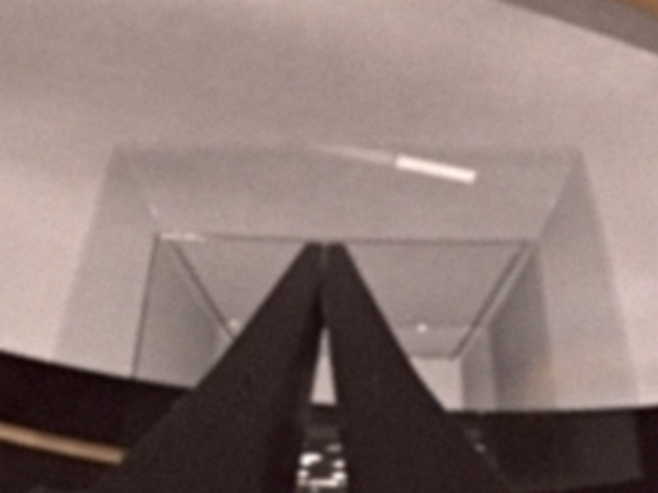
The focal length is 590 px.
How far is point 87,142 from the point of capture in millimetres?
184

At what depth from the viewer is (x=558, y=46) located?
135mm

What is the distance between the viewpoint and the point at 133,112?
169 mm

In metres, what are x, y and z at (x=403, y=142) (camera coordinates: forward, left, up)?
(0.176, -0.022, 0.031)

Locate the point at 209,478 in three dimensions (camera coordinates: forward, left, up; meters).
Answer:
(0.069, 0.015, -0.029)

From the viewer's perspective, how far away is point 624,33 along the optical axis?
0.439 feet

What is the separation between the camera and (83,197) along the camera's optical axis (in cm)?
22.0

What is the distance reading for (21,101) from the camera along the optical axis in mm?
165

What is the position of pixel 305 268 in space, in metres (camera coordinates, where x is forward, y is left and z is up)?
(0.114, 0.005, -0.004)

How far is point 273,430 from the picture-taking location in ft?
0.260

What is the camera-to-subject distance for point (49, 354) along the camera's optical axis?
503 mm

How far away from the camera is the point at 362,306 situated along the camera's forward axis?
0.336 feet

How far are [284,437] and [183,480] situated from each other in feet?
0.074
